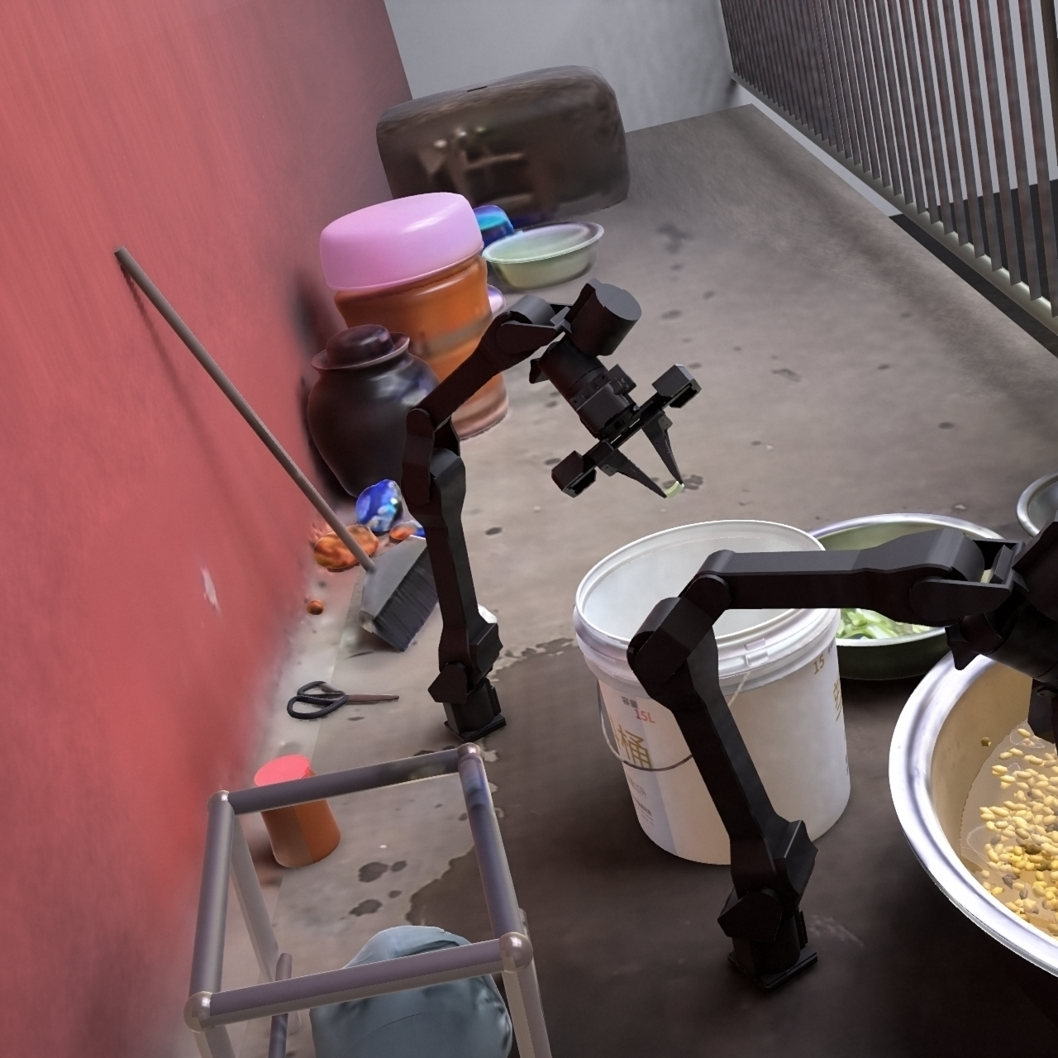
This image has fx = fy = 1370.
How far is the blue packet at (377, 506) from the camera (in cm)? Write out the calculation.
Physical size ≈ 8.8 cm
Edge pixels: (355, 510), (402, 502)
Apparent size = √((402 - 355)² + (510 - 502)²) = 48 px
Depth = focal length · physical size / apparent size = 1370 · 8.8 / 48 = 251.2 cm
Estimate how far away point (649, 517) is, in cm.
234.8
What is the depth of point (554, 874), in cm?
154.3
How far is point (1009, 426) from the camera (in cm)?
235.5
